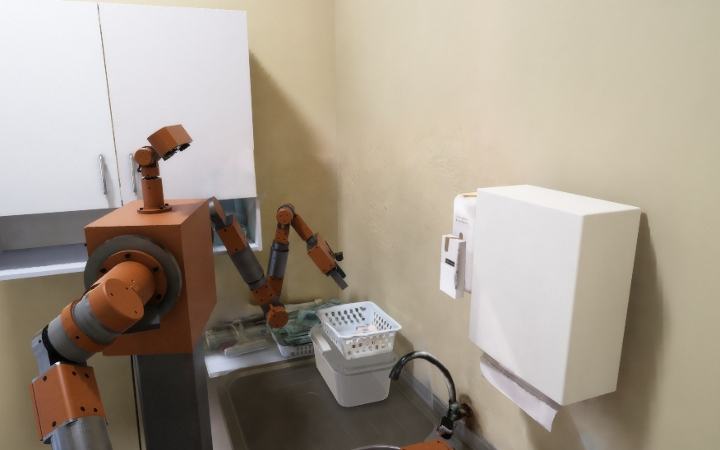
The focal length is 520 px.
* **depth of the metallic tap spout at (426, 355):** 4 feet.
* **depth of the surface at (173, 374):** 4 feet.
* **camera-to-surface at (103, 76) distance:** 4 feet.
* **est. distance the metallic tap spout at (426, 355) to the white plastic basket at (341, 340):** 1 foot.
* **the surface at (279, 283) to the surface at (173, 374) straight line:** 2 feet.
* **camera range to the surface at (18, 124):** 4 feet.
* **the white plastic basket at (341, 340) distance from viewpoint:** 5 feet.
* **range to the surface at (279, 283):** 5 feet.
